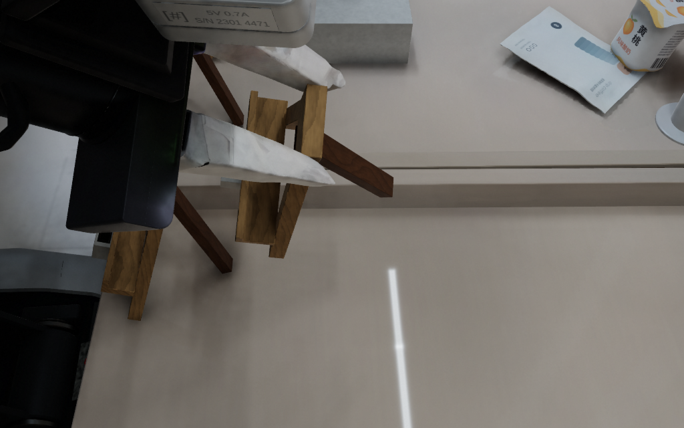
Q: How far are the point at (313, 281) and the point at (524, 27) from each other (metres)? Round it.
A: Straight-line distance, the point at (313, 281) to the point at (524, 27): 0.36 meters.
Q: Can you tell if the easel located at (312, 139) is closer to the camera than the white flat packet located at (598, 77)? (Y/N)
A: Y
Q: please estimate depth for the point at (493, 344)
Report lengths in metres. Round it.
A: The point at (493, 344) has a depth from the camera of 0.47 meters.
